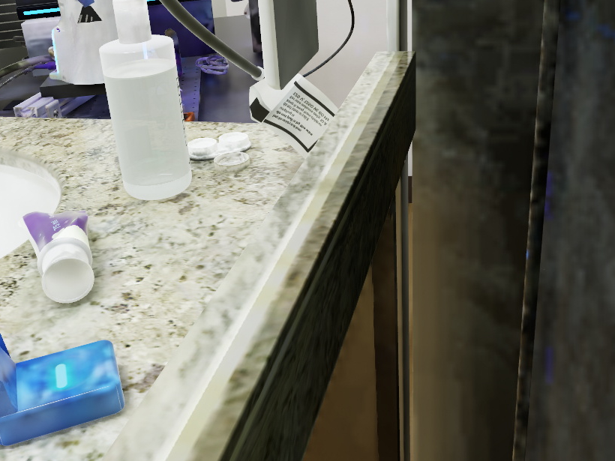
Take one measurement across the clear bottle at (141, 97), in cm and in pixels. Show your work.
Physical span ≈ 5.6 cm
Edge pixels: (108, 103), (179, 91)
Span in pixels = √((179 − 108)² + (103 − 91)²) = 72 px
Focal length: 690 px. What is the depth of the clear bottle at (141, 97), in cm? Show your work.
Distance from the camera = focal length × physical span ÷ span in pixels = 690 × 5.6 ÷ 72 = 53.7 cm
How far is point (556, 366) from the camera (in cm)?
64.0
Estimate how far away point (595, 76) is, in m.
0.500
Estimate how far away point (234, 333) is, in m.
0.265
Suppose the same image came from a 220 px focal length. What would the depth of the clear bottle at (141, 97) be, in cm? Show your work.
Distance from the camera = focal length × physical span ÷ span in pixels = 220 × 5.6 ÷ 72 = 17.1 cm
